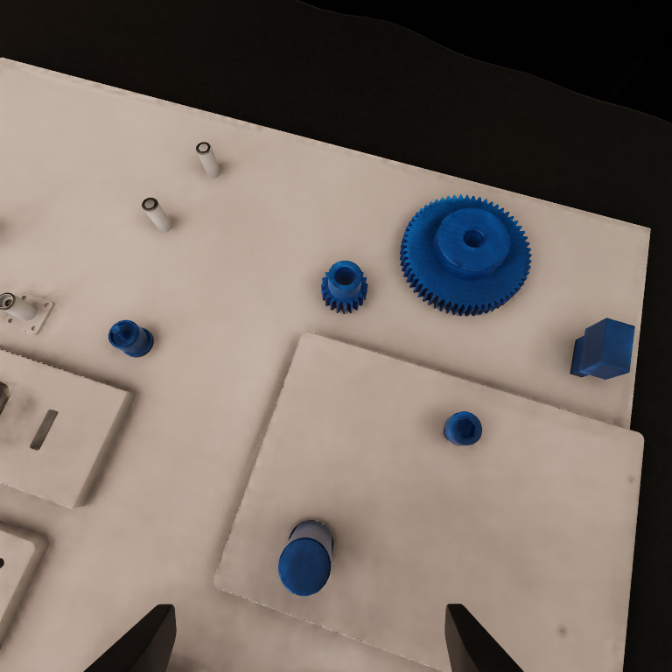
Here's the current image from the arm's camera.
Question: I'd like to know the vertical offset, gripper frame, from my fingers' line to the small blue cylinder at (458, 435). In centimeters, please. Reply in plain English.
Answer: Moving 2.9 centimetres up aligns it.

Question: So is the blue block left of the fingers, or right of them? Reply in plain English.
Answer: I'm going with right.

Question: Relative to the hand, does the blue round disc at (494, 260) fall on the left or right? Reply in plain English.
Answer: right

